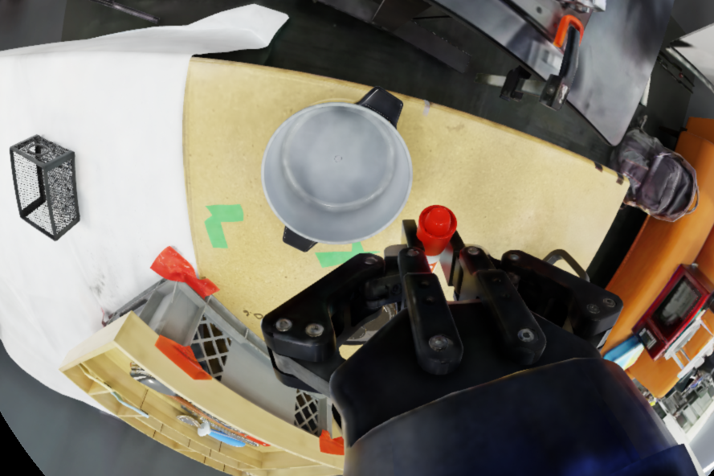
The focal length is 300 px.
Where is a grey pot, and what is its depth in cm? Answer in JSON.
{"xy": [327, 169], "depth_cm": 29.3}
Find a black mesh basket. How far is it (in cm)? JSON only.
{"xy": [38, 203], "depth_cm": 24.4}
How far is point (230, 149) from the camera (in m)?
0.278
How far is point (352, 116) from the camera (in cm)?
27.4
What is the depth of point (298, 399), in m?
0.486
